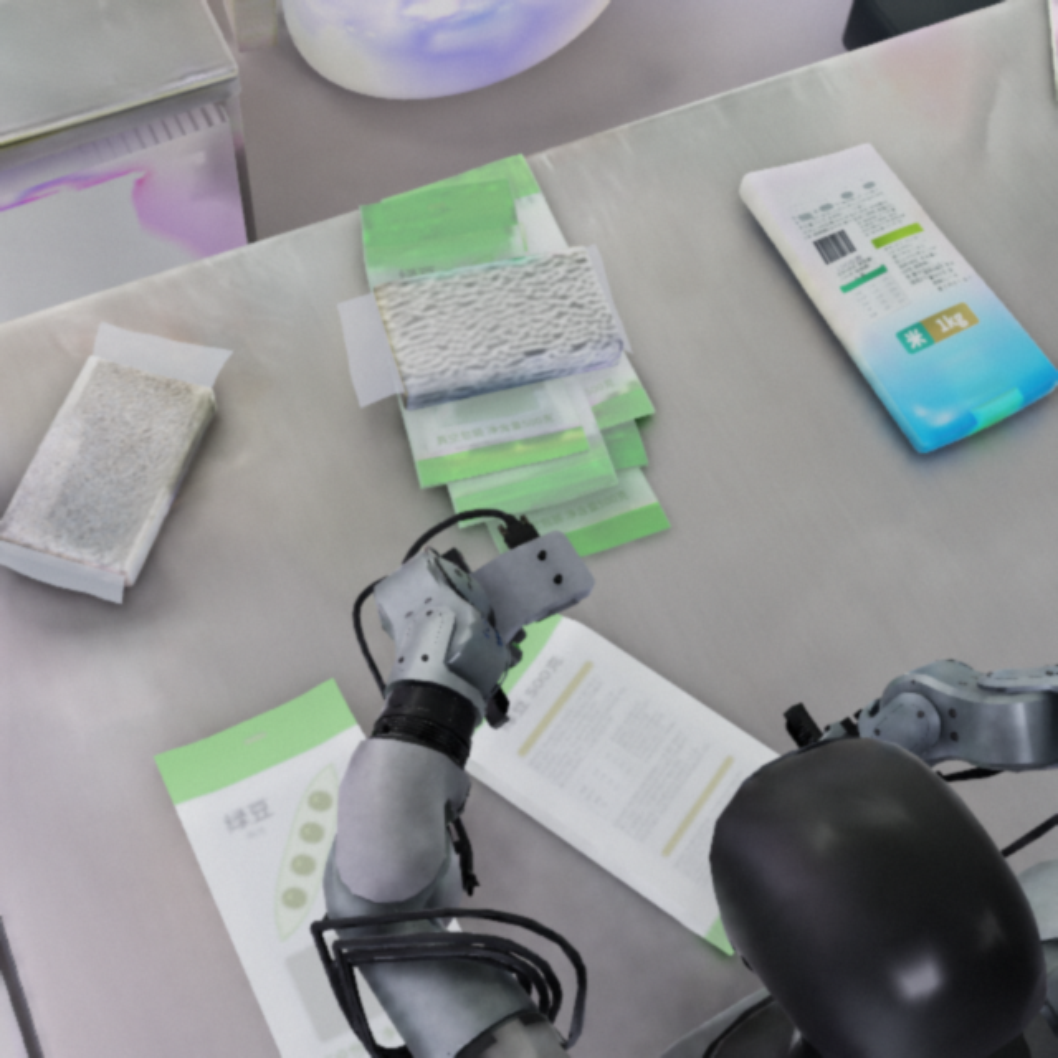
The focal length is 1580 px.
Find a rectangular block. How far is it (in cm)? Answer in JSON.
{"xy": [91, 465], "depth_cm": 120.3}
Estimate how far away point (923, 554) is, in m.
1.250
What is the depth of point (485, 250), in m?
1.341
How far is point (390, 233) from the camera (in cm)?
134.1
